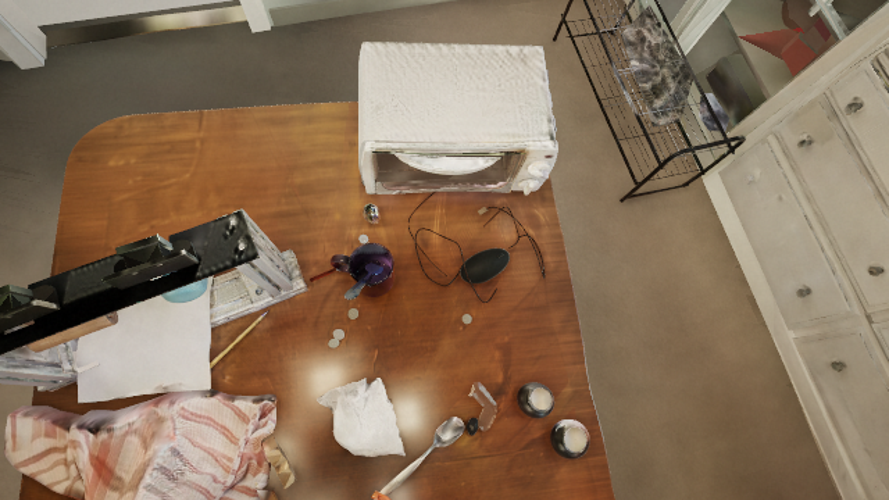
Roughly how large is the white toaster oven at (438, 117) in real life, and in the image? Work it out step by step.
Real span ~ 34.9 cm
Endpoints: (358, 117), (554, 119)
Apparent span = sqrt((554 - 358)**2 + (119 - 117)**2) = 196 px
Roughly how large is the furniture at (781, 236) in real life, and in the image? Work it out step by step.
Real span ~ 63.7 cm
Endpoints: (741, 155), (825, 323)
Apparent span = sqrt((825 - 741)**2 + (323 - 155)**2) = 188 px
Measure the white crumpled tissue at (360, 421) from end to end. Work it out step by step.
Real span ~ 13.1 cm
Endpoints: (348, 384), (372, 456)
Apparent span = sqrt((372 - 348)**2 + (456 - 384)**2) = 76 px
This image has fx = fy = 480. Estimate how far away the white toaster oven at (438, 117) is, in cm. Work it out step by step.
Distance from the camera = focal length * real span / apparent span = 480 * 34.9 / 196 = 85.5 cm
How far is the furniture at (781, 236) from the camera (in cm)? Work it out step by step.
Distance from the camera = focal length * real span / apparent span = 480 * 63.7 / 188 = 162.6 cm
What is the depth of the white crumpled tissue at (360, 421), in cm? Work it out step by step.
Distance from the camera = focal length * real span / apparent span = 480 * 13.1 / 76 = 82.7 cm
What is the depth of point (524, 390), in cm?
86.4
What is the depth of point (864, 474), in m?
1.541
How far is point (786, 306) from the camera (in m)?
1.703
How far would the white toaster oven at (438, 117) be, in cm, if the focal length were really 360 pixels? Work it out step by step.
Distance from the camera = focal length * real span / apparent span = 360 * 34.9 / 196 = 64.1 cm
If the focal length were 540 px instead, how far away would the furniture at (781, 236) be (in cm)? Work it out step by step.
Distance from the camera = focal length * real span / apparent span = 540 * 63.7 / 188 = 183.0 cm
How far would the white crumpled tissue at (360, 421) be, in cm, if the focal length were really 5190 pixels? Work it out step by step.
Distance from the camera = focal length * real span / apparent span = 5190 * 13.1 / 76 = 894.6 cm
